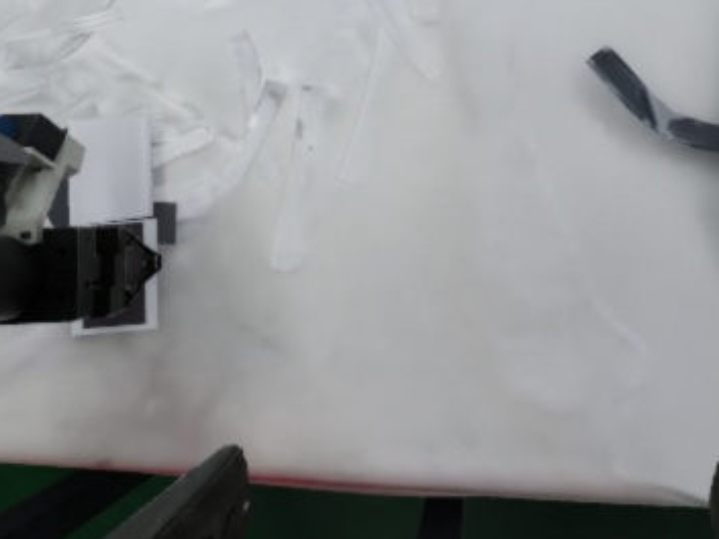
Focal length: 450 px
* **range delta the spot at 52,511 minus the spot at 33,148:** 293 mm
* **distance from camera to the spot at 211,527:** 95 mm
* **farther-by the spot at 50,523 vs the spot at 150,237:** 200 mm
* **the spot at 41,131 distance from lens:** 373 mm
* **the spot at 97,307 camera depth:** 386 mm
